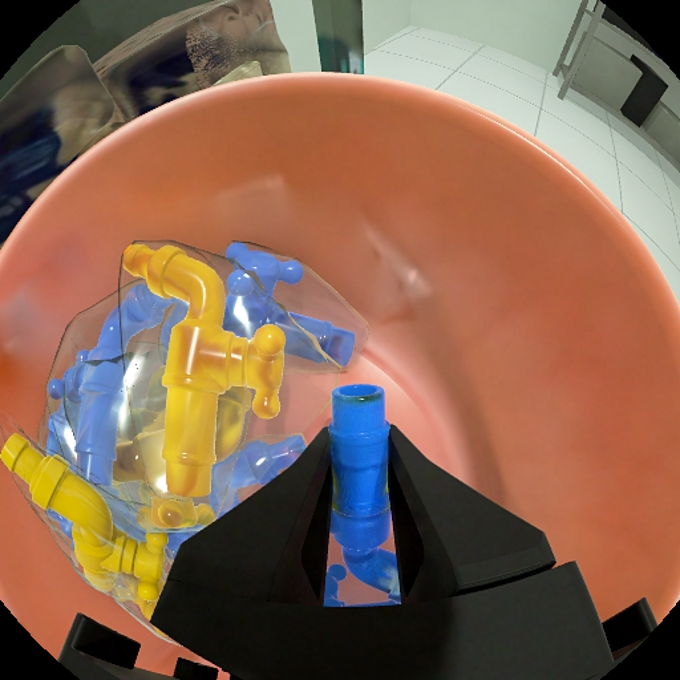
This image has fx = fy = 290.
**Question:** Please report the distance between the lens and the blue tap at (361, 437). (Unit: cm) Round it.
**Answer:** 9

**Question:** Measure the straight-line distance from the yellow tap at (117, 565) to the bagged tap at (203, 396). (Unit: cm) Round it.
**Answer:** 10

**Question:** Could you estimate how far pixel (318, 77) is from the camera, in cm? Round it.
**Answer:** 8

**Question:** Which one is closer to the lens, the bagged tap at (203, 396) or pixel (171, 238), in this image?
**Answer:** bagged tap at (203, 396)

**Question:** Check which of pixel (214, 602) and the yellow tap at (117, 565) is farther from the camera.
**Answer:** yellow tap at (117, 565)

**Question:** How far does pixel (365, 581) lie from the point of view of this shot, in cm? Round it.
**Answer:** 10

